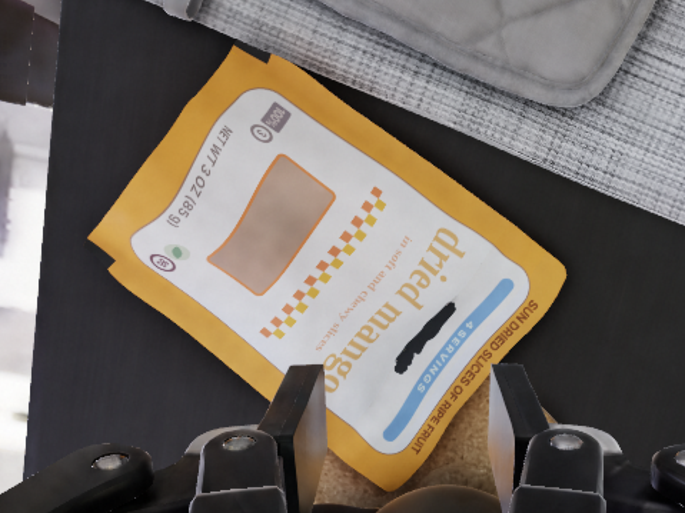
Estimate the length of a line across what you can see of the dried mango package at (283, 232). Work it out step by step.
Real size ≈ 18.6 cm
Edge pixels: (162, 140), (481, 383)
Size in the image = √((481 − 162)² + (383 − 140)²) = 401 px
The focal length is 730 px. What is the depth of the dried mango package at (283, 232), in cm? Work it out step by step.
Depth = focal length × real size ÷ size in the image = 730 × 18.6 ÷ 401 = 33.9 cm
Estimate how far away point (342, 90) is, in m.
0.352
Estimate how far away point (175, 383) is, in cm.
38.2
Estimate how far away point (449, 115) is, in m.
0.354
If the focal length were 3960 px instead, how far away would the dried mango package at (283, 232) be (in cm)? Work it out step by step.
Depth = focal length × real size ÷ size in the image = 3960 × 18.6 ÷ 401 = 183.7 cm
